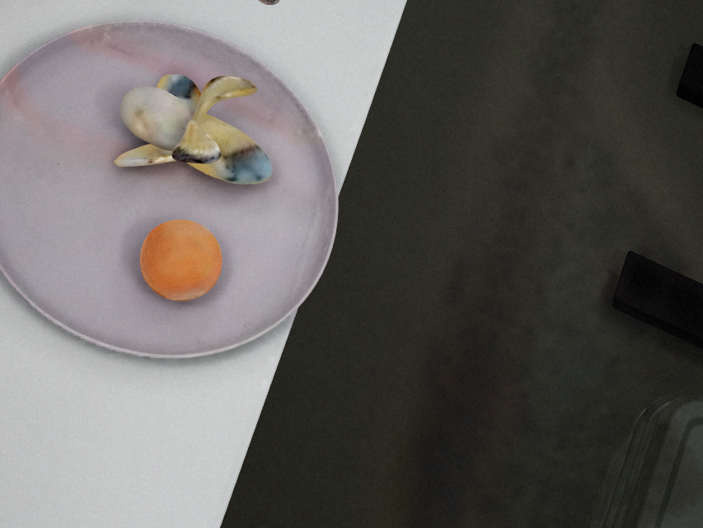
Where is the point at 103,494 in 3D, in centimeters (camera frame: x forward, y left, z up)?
(138.6, 16.9, -15.7)

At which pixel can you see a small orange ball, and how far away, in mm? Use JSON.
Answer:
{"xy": [175, 253], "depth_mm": 1425}

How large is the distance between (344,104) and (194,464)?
319 mm

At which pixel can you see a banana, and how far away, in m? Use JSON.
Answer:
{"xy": [225, 148], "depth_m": 1.469}

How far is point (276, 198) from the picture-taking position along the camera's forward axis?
1.506m

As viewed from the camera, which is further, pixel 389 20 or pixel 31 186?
pixel 389 20

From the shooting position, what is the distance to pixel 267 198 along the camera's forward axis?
1504 mm

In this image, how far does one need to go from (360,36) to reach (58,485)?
0.441 metres

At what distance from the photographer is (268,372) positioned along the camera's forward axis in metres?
1.456

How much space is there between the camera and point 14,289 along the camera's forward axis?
1.427 meters

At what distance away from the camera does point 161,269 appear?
142.3 centimetres

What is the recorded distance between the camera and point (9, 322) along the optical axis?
1.416 m

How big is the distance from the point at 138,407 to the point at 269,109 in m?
0.261

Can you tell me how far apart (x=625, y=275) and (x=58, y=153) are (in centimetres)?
91.3

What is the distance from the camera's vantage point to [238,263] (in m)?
1.477

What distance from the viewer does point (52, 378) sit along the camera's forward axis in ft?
4.623

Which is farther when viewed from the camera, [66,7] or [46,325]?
[66,7]

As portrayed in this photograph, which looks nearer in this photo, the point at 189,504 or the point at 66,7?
the point at 189,504

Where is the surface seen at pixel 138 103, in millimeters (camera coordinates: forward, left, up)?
(1461, 153, 115)
